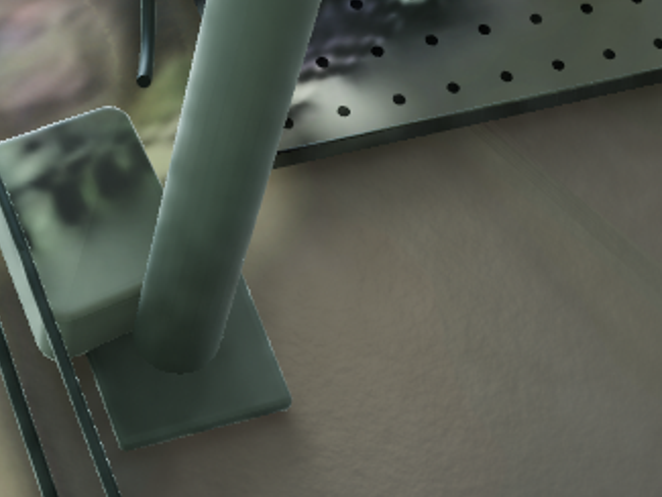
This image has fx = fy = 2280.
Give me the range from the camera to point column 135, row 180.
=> Approximately 90.1 cm.
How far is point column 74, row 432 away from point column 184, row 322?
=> Around 6.6 cm.
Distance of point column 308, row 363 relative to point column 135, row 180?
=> About 9.9 cm, straight-line.
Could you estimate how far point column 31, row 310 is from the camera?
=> It's roughly 88.1 cm from the lens.
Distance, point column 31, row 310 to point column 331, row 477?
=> I'd say 13.1 cm.
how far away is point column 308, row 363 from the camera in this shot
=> It's about 91.4 cm away.
